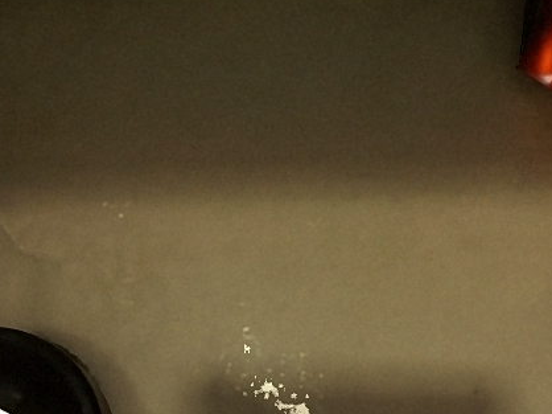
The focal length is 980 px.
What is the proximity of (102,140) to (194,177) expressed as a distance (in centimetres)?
4.4

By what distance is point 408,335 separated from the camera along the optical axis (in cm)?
36.7

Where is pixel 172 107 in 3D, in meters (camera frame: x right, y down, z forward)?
(-0.044, -0.042, 0.421)

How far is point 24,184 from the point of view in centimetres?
41.0

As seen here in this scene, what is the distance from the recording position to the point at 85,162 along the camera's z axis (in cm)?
41.2

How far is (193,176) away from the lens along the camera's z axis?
0.405 meters

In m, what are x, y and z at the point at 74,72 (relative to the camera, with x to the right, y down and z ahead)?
(-0.086, -0.058, 0.433)

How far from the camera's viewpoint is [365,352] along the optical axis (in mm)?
365

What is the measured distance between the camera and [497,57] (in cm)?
41.9

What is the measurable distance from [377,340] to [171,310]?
80mm

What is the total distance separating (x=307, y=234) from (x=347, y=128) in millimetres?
51

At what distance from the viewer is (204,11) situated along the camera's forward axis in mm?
442

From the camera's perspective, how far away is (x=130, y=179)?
1.335 ft

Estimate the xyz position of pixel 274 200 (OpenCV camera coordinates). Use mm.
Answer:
(-1, -3, 397)

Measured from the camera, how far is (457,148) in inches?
15.77

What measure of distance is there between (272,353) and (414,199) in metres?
0.085

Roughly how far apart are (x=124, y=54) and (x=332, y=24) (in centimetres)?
9.1
